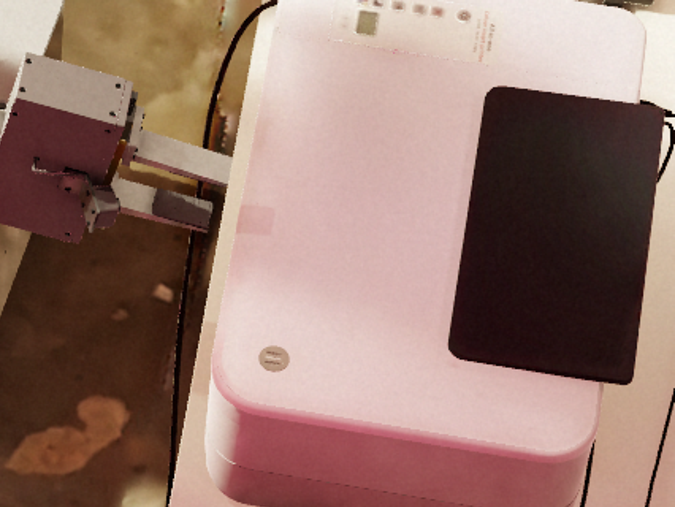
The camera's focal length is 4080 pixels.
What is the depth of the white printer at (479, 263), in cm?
302.3
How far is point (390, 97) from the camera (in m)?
3.128
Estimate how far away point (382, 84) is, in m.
3.134
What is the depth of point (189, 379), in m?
4.041
